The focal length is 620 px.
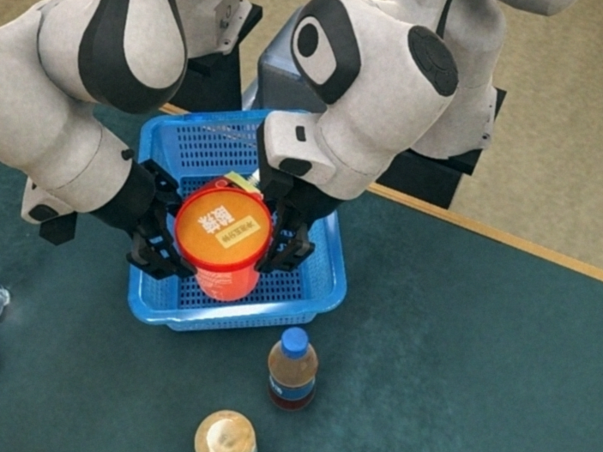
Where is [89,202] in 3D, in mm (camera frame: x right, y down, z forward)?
(-213, -23, 630)

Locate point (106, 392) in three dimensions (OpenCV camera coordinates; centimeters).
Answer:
(-24.9, 21.3, 79.9)

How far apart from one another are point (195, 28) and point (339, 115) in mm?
586

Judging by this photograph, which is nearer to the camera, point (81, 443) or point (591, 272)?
point (81, 443)

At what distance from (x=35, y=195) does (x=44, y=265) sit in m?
0.288

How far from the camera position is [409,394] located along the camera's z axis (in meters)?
0.813

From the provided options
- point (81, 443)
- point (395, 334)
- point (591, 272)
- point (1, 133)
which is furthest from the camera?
point (591, 272)

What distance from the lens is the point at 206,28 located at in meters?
1.110

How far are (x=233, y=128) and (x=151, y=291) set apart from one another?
2.129 feet

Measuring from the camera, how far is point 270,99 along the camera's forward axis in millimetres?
1200

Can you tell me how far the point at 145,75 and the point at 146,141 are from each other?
39.0 cm

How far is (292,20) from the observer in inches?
47.45

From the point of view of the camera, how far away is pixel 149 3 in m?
0.528

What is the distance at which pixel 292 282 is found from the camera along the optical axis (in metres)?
0.903

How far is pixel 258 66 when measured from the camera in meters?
1.161

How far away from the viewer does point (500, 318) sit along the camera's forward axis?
883mm

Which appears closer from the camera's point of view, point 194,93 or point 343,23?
point 343,23
